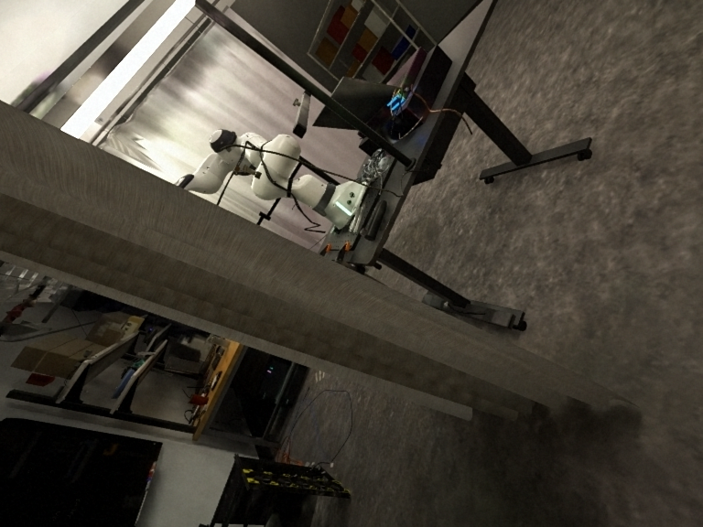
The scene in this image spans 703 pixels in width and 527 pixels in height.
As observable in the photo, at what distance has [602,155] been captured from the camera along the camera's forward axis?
1289mm

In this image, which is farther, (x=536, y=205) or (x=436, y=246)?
(x=436, y=246)

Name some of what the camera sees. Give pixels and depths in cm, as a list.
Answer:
- black cylinder [371,231]: 87.6 cm

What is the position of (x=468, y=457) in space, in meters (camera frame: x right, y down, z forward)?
(0.501, 0.835, 1.147)

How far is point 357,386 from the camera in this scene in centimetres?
201.2

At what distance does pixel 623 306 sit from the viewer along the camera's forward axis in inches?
37.77

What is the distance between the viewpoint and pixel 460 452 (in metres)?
1.182

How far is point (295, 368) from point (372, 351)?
7.443ft

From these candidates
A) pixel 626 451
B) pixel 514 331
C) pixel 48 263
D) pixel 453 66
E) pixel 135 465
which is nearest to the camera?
pixel 48 263

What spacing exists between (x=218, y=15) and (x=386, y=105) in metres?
0.619

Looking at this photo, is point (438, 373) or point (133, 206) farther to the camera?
point (438, 373)

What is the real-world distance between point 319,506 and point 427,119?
2302 millimetres

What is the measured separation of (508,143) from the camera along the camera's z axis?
147.8 cm

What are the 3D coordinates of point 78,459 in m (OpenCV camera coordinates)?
(-1.584, 1.138, 1.549)

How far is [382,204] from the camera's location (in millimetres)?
910

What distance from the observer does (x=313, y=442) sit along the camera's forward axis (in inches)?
84.18

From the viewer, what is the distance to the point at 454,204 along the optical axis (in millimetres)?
2092

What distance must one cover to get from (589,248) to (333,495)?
1835 mm
